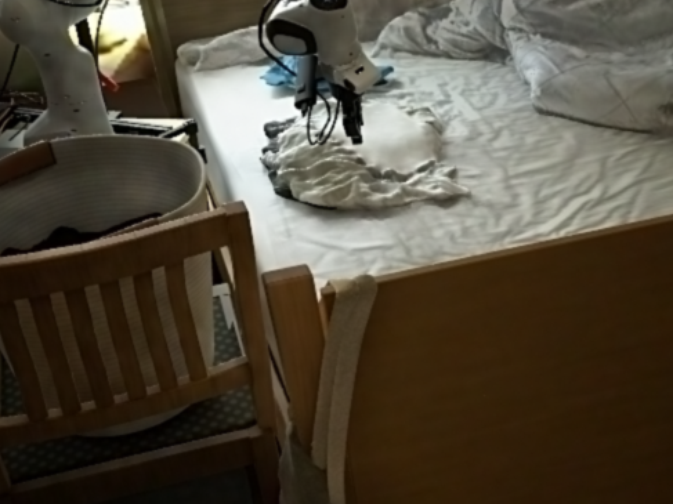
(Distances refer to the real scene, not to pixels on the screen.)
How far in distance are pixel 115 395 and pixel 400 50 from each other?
158.2 centimetres

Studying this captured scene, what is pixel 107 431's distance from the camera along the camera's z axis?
168.0 centimetres

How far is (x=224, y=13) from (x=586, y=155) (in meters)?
1.304

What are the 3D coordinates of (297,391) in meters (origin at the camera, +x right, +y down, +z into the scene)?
(-0.054, 0.196, 1.420)

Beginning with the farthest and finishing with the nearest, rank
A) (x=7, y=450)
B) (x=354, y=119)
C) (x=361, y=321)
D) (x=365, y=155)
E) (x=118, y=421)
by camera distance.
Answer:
(x=365, y=155), (x=354, y=119), (x=7, y=450), (x=118, y=421), (x=361, y=321)

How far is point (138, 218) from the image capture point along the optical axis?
1820mm

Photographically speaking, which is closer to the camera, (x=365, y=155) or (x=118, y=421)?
(x=118, y=421)

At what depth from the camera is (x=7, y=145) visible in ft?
7.903

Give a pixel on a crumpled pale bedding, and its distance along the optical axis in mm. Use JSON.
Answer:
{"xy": [250, 49], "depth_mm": 2949}

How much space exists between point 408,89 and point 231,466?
1.325 m

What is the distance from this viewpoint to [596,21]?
102.09 inches

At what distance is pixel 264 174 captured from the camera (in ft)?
7.769

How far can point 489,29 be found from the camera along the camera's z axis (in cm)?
282.8

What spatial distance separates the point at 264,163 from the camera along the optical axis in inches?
93.98

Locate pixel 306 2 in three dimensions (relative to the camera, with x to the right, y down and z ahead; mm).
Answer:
(-57, -470, 1930)

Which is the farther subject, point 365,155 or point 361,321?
point 365,155

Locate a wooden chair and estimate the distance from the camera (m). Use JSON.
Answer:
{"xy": [227, 419], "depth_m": 1.725}

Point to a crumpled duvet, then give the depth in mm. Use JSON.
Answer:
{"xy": [612, 65], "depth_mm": 2480}

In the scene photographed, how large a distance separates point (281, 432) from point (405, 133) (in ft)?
2.579

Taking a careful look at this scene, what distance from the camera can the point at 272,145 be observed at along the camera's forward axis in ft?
8.103
